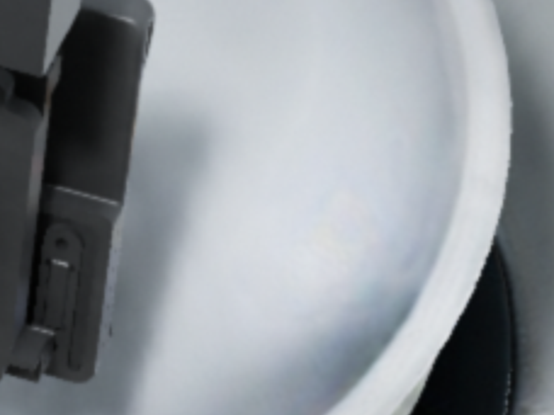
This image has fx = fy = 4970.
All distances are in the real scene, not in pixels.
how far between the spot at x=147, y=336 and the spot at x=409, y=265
Roughly 0.07 m.
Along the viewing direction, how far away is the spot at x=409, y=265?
Roughly 1.20 m.
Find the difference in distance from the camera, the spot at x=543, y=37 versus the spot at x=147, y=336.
Roughly 0.21 m.
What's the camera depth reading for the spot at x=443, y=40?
Roughly 1.22 m.
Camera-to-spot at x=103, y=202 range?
Roughly 1.10 m.
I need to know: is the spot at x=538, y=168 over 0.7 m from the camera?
Yes.
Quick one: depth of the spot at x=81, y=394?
Roughly 1.18 m.
